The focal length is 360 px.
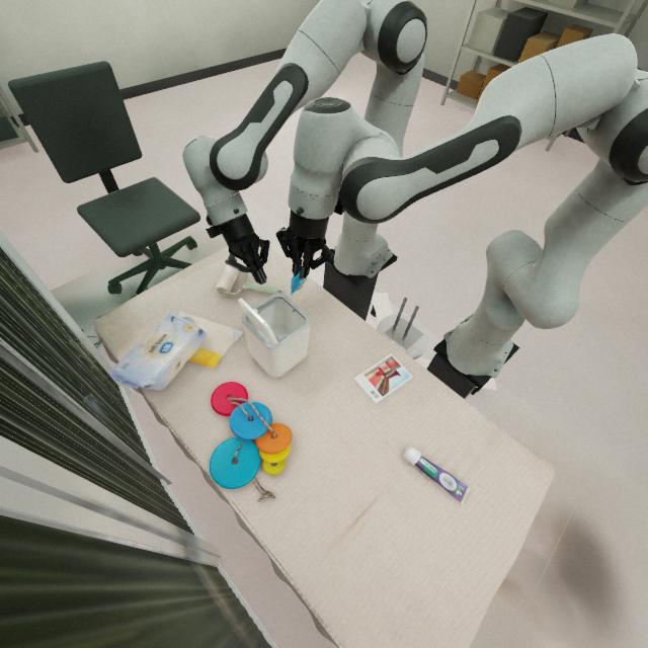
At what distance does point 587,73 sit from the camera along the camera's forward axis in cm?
46.2

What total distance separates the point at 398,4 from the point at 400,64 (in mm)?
90

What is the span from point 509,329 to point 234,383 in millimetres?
712

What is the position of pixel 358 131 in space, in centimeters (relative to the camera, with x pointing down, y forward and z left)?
(-29.9, 55.2, -5.4)

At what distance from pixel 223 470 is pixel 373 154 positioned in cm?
72.7

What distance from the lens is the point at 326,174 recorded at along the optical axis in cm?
58.0

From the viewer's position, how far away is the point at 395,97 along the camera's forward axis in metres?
0.815

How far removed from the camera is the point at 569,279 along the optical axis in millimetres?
693

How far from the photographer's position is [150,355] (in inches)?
36.03

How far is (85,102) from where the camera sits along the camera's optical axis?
1.548m

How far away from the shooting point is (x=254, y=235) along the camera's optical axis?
0.885m

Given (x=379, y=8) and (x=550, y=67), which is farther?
(x=379, y=8)

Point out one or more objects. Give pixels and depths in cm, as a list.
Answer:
- orange disc (267,447): 83.8 cm
- white bin (276,349): 86.0 cm
- blue disc (239,422): 87.2 cm
- tissue pack (160,362): 90.6 cm
- colourful discs (222,464): 83.2 cm

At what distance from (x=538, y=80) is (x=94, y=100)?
1.817 m

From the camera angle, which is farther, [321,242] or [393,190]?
[321,242]

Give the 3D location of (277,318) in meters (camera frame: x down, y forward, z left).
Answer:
(-0.016, 1.032, 0.134)

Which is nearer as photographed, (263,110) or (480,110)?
(480,110)

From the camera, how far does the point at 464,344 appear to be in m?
0.981
